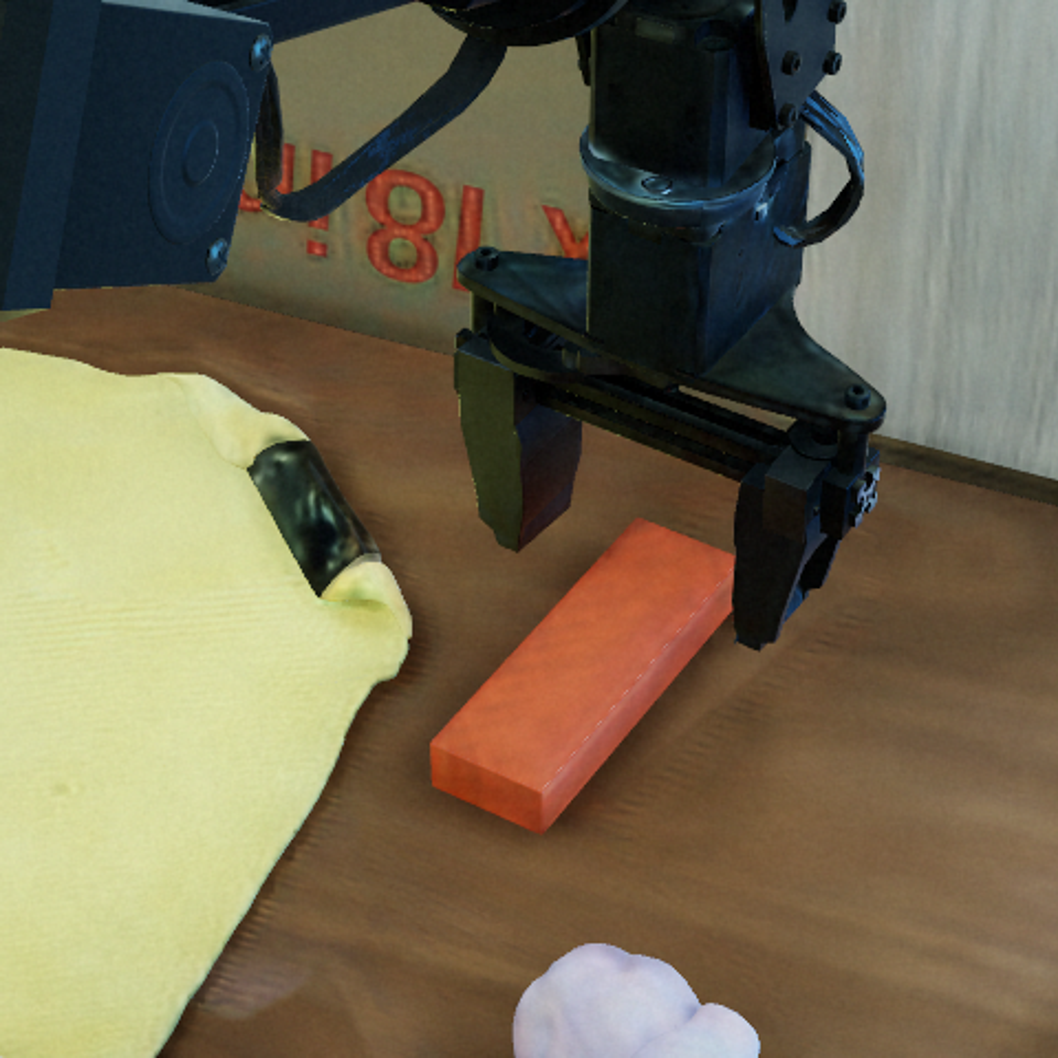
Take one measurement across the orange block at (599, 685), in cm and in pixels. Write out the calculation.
Real span: about 3.1 cm
Opposite edges: (533, 629), (638, 718)
Span in the image = sqrt((638 - 533)^2 + (718 - 629)^2) = 138 px
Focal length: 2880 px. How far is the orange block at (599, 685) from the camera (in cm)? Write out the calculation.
Depth = focal length * real span / span in the image = 2880 * 3.1 / 138 = 64.7 cm
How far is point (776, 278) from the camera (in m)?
0.60
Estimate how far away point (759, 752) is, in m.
0.63
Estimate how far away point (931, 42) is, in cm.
64.8
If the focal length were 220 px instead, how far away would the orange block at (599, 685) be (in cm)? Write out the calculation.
Depth = focal length * real span / span in the image = 220 * 3.1 / 138 = 4.9 cm
